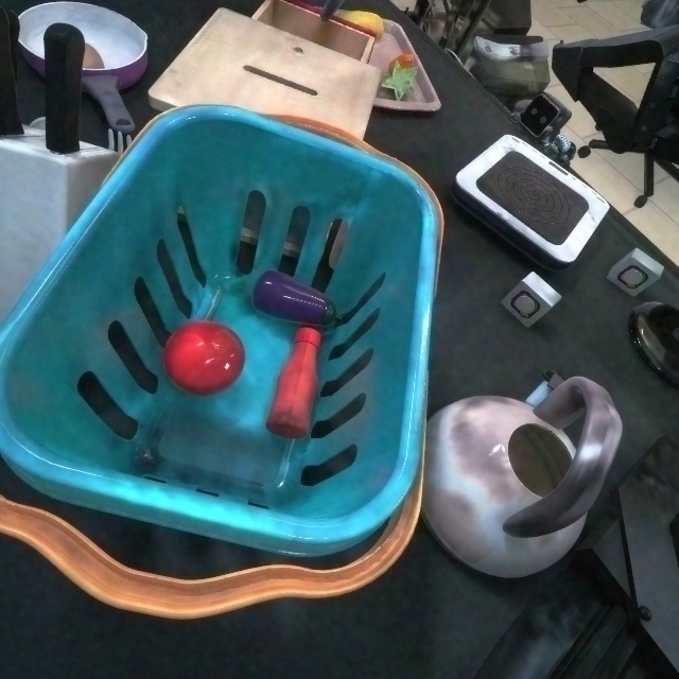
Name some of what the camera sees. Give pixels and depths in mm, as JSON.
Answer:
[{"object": "white toy stove", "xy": [532, 197], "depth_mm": 485}, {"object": "toy knife", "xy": [66, 69], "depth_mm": 205}, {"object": "red ball", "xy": [215, 361], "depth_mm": 282}, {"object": "toy eggplant", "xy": [306, 309], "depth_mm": 336}, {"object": "teal basket", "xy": [207, 145], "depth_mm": 280}]

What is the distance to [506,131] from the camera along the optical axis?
61.2 centimetres

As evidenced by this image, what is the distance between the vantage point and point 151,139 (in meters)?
0.241

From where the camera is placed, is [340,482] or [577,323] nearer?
[340,482]

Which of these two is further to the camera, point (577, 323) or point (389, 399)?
point (577, 323)

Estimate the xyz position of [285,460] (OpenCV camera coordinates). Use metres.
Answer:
(-0.037, 0.084, 0.302)

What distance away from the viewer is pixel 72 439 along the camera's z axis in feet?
0.671

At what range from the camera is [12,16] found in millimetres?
231

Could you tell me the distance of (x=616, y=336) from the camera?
0.457 metres

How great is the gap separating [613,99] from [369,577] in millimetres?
267

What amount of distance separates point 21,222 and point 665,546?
45.2 cm

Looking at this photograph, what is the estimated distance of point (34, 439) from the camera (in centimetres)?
15.8

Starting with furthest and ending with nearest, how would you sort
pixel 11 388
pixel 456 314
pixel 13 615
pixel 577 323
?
1. pixel 577 323
2. pixel 456 314
3. pixel 13 615
4. pixel 11 388

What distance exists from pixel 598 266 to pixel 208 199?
0.444m

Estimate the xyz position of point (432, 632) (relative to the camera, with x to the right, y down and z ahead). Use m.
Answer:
(0.058, 0.184, 0.275)

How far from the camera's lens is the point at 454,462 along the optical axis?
284 mm

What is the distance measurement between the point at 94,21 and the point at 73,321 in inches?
17.49

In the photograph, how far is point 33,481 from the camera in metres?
0.162
